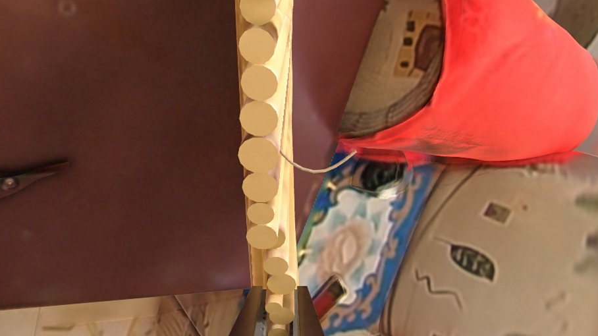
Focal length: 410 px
[INFO] sideways alignment to the red handled scissors at (10, 180) (inches; use signs: + is right): -10.5
[INFO] depth to the red handled scissors at (10, 180) (inches): 15.5
[INFO] the red handled scissors at (10, 180) up/down offset (gripper frame) (inches; use signs: + is down): -1.3
